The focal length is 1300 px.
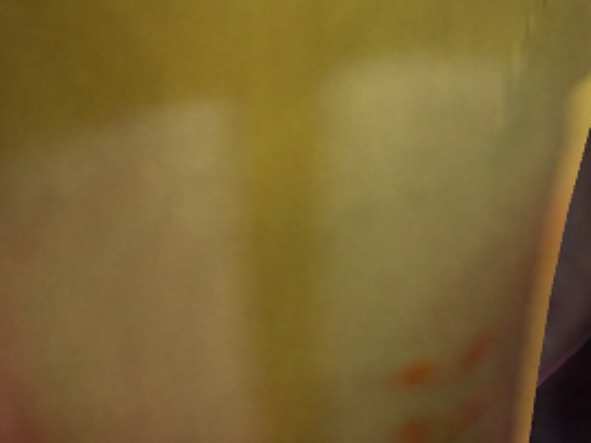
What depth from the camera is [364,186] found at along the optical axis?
0.061 m

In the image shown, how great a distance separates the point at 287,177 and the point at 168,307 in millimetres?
10

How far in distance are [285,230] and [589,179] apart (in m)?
0.061

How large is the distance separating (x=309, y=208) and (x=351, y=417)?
21mm

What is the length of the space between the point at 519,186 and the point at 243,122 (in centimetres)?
1.8

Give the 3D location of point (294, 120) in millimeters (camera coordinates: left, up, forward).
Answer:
(0, 4, 56)

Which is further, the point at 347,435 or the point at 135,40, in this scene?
the point at 347,435

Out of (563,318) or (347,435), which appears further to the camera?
(563,318)

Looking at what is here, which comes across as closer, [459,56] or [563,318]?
[459,56]

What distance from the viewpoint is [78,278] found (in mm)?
61

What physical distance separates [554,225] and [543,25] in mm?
17

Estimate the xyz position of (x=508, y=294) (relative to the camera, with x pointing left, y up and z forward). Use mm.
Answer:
(-12, -4, 76)

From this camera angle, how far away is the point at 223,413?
73mm

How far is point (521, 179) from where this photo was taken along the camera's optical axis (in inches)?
2.63

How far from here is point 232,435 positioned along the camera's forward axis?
0.245 ft

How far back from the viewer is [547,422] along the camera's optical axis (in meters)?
0.142

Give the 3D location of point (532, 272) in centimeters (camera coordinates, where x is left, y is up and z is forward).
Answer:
(-1.4, -0.3, 7.6)

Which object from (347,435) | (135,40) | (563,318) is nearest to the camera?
(135,40)

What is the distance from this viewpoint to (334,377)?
0.240 feet

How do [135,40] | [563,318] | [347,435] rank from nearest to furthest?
[135,40]
[347,435]
[563,318]

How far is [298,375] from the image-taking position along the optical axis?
7.2cm

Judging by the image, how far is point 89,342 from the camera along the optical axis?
6.5 cm

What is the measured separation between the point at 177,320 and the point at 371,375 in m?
0.014
